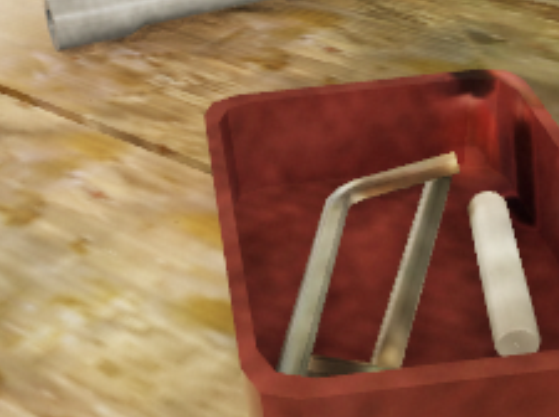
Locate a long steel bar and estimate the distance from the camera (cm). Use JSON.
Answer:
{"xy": [83, 21], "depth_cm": 35.0}

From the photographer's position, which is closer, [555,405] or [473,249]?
[555,405]

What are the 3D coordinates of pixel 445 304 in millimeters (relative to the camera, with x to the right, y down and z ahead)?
(36, 21, 230)

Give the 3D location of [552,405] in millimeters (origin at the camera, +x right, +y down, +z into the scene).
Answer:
(46, 34, 183)

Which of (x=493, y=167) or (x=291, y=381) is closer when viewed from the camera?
(x=291, y=381)

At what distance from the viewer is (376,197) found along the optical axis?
0.267 metres

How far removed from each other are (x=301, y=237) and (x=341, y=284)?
2.1 centimetres

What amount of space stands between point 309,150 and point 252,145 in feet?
0.049

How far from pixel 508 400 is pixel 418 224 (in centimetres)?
7.1

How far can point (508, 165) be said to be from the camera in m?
0.269

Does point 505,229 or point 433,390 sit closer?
point 433,390

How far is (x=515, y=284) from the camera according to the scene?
0.221 m

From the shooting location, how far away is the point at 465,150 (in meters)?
0.275

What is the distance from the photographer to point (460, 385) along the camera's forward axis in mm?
177

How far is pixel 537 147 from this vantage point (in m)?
0.249

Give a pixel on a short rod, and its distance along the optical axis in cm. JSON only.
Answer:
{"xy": [498, 271], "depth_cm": 22.5}

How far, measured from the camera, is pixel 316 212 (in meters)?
0.262

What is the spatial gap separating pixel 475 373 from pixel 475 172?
105 mm

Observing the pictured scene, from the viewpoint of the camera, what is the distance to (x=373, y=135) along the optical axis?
270 mm
